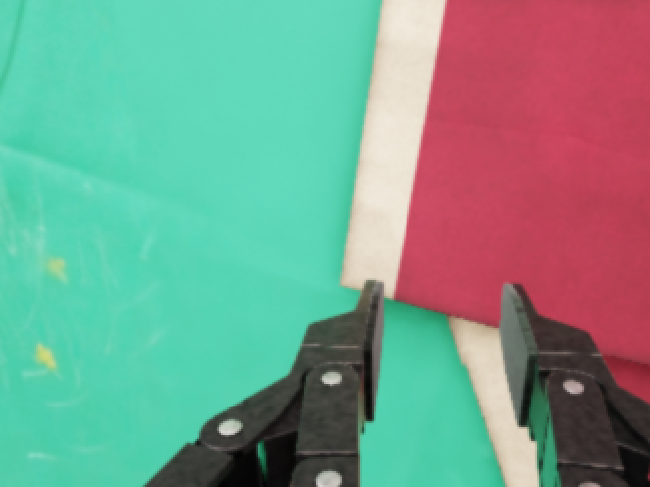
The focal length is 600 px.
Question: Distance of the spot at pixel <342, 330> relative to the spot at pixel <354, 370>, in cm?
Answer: Best guess: 1.7 centimeters.

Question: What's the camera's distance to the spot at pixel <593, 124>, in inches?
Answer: Close to 7.8 inches.

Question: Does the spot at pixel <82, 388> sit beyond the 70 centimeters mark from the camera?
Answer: No

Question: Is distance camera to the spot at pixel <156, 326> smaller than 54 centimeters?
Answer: Yes

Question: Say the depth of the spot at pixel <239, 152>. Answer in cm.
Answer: Close to 26.1 centimeters.

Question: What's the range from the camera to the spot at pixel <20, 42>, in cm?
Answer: 29.1 centimeters.

